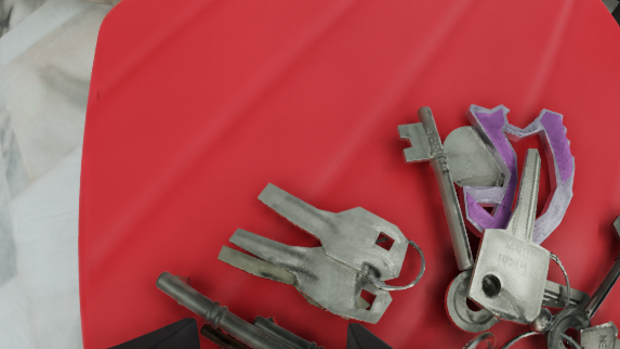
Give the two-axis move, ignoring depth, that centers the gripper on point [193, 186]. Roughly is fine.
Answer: 3 centimetres to the left / 3 centimetres up
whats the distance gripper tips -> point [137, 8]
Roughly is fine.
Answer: ~15 centimetres
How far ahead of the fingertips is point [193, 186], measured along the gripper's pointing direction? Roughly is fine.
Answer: ~4 centimetres
